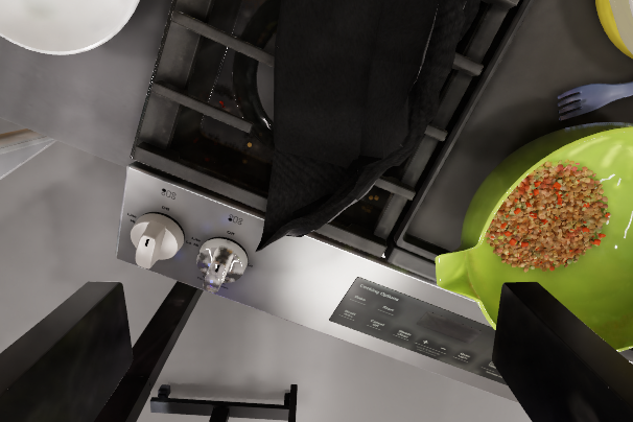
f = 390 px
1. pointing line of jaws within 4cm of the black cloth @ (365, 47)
No.
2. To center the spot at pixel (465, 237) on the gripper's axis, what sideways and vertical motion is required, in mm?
You'd move 116mm right and 58mm down.
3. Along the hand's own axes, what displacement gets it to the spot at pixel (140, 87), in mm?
Go 189mm left, 54mm up and 346mm forward.
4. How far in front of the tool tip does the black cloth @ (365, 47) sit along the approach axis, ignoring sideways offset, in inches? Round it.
Around 8in forward.
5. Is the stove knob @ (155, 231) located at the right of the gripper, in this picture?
No.
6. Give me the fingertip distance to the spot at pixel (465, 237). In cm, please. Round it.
23cm in a straight line.
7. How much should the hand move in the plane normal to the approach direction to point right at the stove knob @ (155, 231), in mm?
The gripper should go 153mm left and 80mm down.
